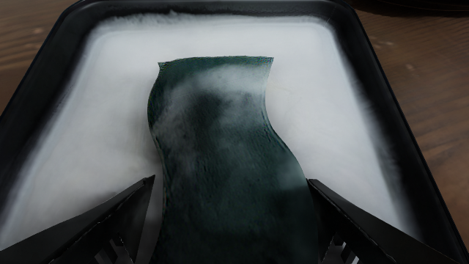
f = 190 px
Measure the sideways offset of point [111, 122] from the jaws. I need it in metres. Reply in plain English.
The left/right displacement of point [111, 122] relative to the tool tip is 0.065 m to the left.
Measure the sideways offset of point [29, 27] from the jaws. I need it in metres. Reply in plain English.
The left/right displacement of point [29, 27] relative to the tool tip is 0.189 m to the left.
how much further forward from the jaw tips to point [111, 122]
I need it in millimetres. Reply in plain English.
Along where the gripper points, the separation between its tips and point [111, 122] is 18 mm.
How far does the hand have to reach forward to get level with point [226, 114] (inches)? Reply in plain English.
The fingertips would draw level with point [226, 114] after a forward move of 0.5 in.
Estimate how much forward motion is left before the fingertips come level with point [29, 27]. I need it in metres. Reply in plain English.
Ignoring sideways offset, point [29, 27] is ahead of the fingertips along the approach axis by 0.128 m.
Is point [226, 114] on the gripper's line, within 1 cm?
Nope
